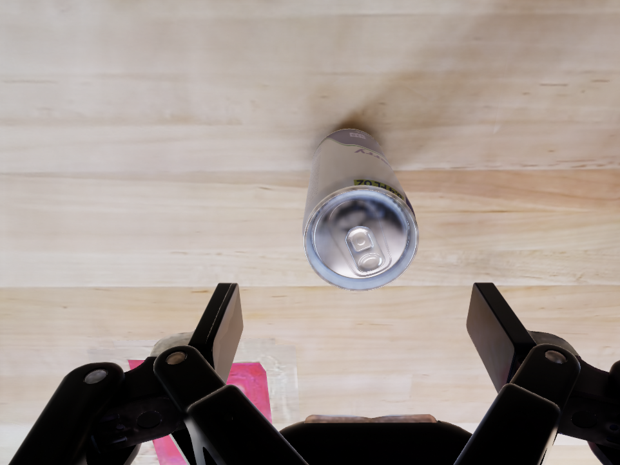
Query: Give the straight-line distance between the can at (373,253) and the tool tip. Measure in centimeters.
Result: 2.3 centimetres
Query: How far apart are the jaw tips and the surface at (411,194)?
[A] 6.3 centimetres [B] 16.3 centimetres [C] 10.1 centimetres [D] 3.9 centimetres
Result: B
Query: How far must I push the gripper forward so the fingertips line up with the surface at (431,397)?
[A] 15.3 centimetres [B] 9.1 centimetres [C] 5.4 centimetres
Result: A
